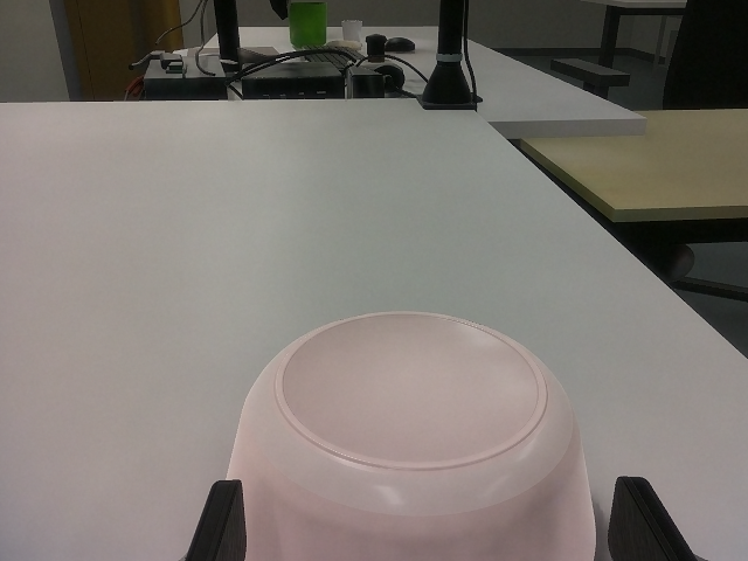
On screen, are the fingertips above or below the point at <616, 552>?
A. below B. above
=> B
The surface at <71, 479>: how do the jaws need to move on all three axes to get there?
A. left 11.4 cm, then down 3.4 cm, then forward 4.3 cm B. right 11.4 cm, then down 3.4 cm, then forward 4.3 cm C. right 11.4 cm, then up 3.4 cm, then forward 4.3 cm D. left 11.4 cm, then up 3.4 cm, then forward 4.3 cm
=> A
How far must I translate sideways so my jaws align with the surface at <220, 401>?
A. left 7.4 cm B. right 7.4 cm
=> A
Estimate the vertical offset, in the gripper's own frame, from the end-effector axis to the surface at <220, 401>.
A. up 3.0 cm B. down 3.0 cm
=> B
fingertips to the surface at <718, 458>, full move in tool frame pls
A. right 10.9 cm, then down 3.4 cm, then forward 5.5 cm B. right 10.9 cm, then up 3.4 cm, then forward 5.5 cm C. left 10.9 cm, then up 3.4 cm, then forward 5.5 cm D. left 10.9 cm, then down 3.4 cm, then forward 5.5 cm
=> A
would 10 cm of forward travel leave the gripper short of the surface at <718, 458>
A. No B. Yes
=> A
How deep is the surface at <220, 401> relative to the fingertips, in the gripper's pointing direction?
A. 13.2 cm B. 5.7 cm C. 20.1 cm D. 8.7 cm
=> D
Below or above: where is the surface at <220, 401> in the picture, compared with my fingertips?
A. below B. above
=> B
